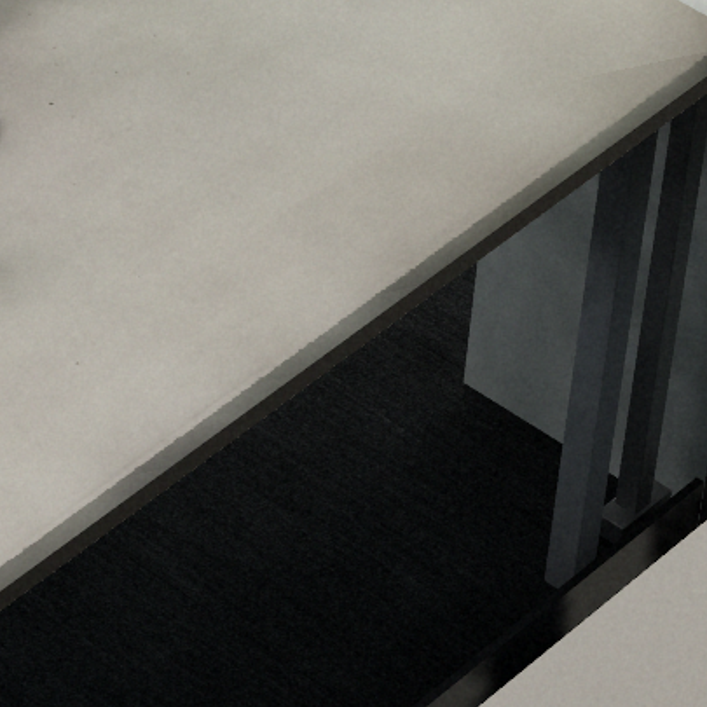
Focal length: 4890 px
Question: I need the depth offset of point (383, 362) relative to point (74, 449), please. In centimetres, please. Leave out the unit.
Answer: 124

Question: I need the depth offset of point (426, 472) relative to point (194, 377), please. In centimetres, please. Leave out the unit.
Answer: 103

Question: Distance of point (383, 362) relative to point (363, 191) in centimetres? Leave out the unit.
Answer: 96

Question: Quick check: how far is point (74, 449) from point (426, 472) in centimetres? Leave out the unit.
Answer: 116

Question: What depth does the camera see point (363, 191) at in centimetres? Leave out the unit.
Answer: 471

Question: What's the distance to point (439, 180) from the camera position in centimetres? Leave out the unit.
Answer: 473

Question: Camera-to-point (53, 384) range in centimetres? Leave out the unit.
Answer: 447

